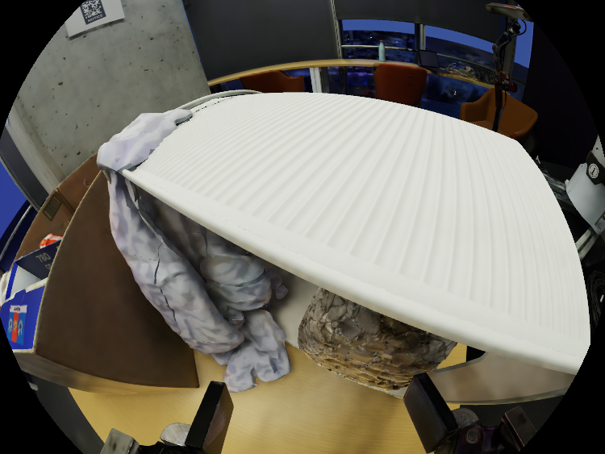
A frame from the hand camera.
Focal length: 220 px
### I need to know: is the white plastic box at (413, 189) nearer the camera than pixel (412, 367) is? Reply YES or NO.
YES

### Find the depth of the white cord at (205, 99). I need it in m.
Approximately 0.192 meters.

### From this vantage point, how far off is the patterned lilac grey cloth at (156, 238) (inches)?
It's roughly 6.9 inches from the lens.

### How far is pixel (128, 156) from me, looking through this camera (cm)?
Roughly 10.5 centimeters.

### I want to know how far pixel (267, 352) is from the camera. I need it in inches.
Roughly 10.5 inches.

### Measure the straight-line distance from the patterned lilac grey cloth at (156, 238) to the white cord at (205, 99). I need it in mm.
Around 156 millimeters.

